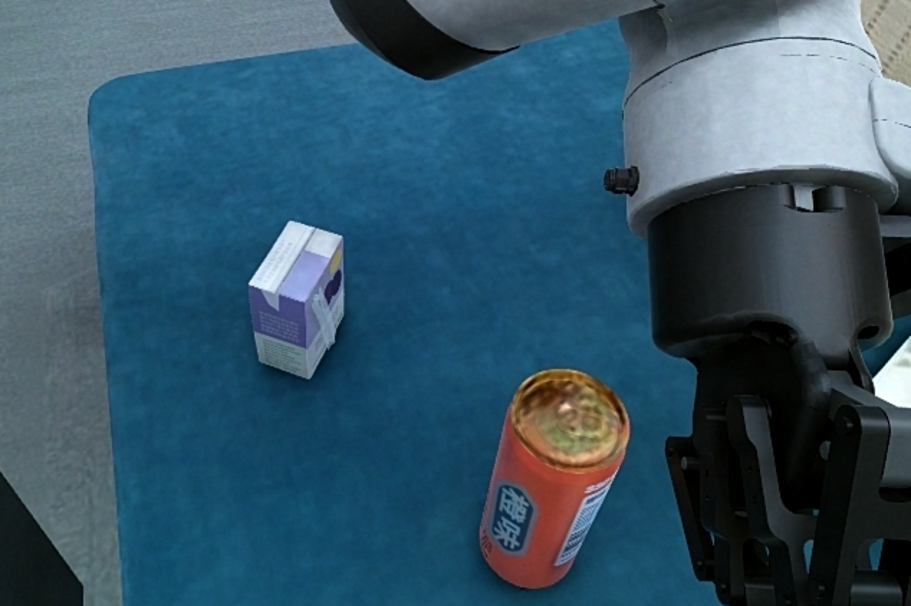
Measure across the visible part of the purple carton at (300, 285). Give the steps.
Actual size ≈ 10.3 cm
Edges: (274, 365), (319, 230)
Apparent size = √((319 − 274)² + (365 − 230)²) = 142 px
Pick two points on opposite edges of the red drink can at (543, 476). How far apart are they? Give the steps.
Actual size ≈ 5.4 cm
Edges: (497, 454), (601, 503)
Apparent size = √((601 − 497)² + (503 − 454)²) = 115 px
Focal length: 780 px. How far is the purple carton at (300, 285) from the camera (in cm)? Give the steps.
Distance from the camera = focal length × actual size ÷ apparent size = 780 × 10.3 ÷ 142 = 56.6 cm
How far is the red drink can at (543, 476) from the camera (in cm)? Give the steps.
Distance from the camera = focal length × actual size ÷ apparent size = 780 × 5.4 ÷ 115 = 36.6 cm
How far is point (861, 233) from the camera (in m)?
0.247
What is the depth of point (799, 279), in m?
0.240
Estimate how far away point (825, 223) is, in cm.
24.4
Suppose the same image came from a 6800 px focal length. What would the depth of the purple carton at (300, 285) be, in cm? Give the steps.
Distance from the camera = focal length × actual size ÷ apparent size = 6800 × 10.3 ÷ 142 = 493.2 cm
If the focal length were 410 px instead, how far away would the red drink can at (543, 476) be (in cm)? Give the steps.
Distance from the camera = focal length × actual size ÷ apparent size = 410 × 5.4 ÷ 115 = 19.3 cm
